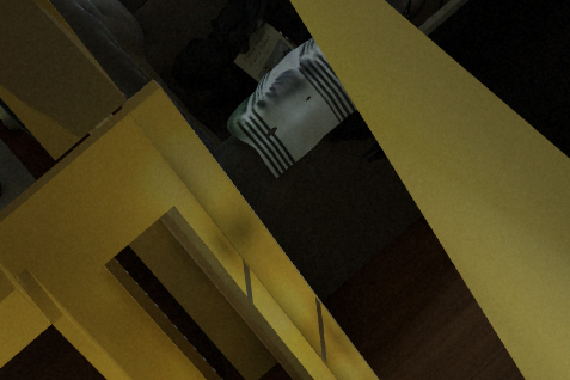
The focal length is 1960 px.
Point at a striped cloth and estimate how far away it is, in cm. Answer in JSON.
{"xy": [293, 127], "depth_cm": 440.9}
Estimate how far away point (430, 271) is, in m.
4.954
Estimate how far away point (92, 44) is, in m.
4.729
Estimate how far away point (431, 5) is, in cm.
447.5
